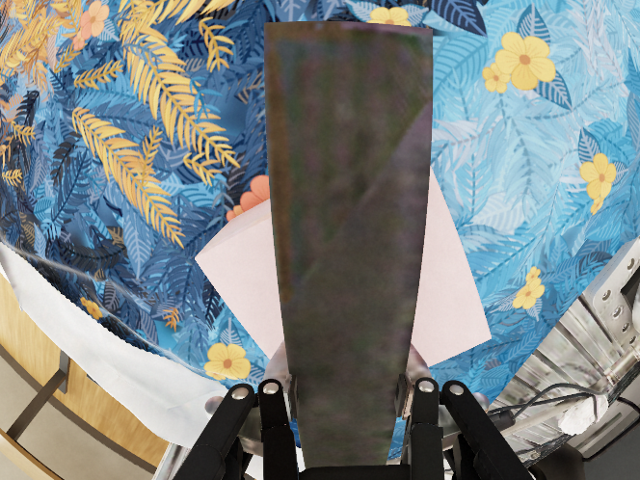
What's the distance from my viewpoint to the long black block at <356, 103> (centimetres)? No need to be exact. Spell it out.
eight centimetres

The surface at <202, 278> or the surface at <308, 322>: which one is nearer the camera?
the surface at <308, 322>

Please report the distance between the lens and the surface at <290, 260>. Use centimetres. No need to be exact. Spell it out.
ten centimetres

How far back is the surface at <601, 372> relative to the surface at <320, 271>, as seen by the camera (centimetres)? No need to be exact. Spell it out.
twenty-two centimetres

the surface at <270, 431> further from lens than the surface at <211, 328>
nope

